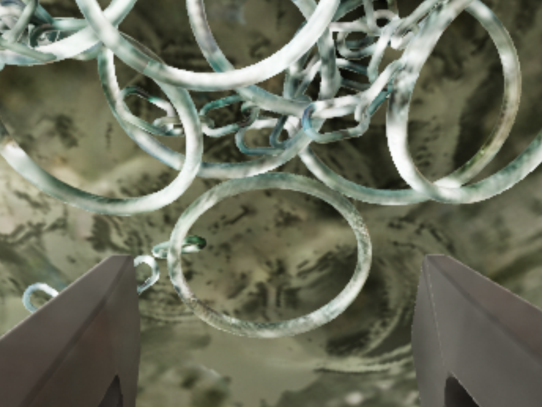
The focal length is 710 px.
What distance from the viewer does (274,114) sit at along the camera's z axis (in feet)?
0.285

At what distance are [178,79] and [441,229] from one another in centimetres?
4.7

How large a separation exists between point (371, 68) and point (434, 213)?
31 mm

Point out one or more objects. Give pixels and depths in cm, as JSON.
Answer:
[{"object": "silver ring", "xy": [301, 324], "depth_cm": 10.1}, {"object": "key ring", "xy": [492, 185], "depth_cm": 8.3}]

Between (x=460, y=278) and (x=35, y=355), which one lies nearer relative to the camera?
(x=35, y=355)

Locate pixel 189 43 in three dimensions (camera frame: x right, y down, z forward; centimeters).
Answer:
(-0.9, -1.9, 8.2)

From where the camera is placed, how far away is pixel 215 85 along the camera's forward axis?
2.61 inches

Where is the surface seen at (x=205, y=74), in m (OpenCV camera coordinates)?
(-0.006, -0.012, 0.067)

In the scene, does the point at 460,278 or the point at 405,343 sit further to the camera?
the point at 405,343

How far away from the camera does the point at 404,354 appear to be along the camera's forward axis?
10.9cm

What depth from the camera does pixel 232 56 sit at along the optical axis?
0.271 feet

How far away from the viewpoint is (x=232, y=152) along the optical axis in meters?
0.089

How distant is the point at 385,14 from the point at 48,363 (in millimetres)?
51

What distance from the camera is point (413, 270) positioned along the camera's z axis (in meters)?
0.100

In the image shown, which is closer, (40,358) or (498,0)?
(40,358)

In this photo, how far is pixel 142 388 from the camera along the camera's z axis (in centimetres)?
11.2

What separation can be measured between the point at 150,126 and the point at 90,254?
0.024 m

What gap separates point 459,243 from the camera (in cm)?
9.8
